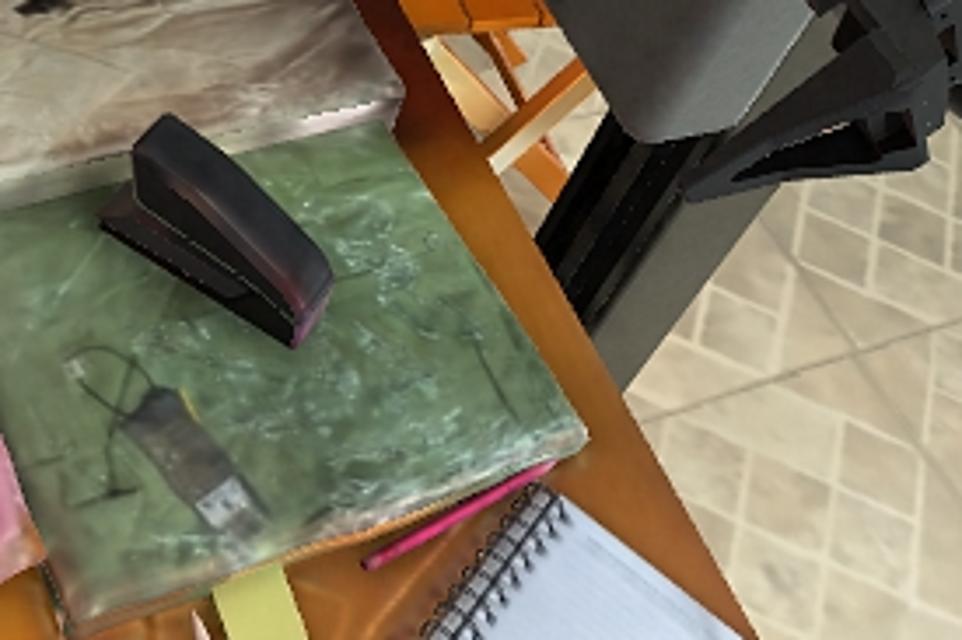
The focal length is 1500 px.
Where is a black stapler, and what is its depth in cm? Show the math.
Location: (267, 253)
Edges: (133, 170), (328, 293)
Apparent size = √((328 − 133)² + (293 − 170)²) = 231 px
Actual size ≈ 12.2 cm
Distance = focal length × actual size ÷ apparent size = 1500 × 12.2 ÷ 231 = 79.2 cm
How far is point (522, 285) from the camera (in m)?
0.90
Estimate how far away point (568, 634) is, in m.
0.75
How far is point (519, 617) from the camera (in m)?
0.75
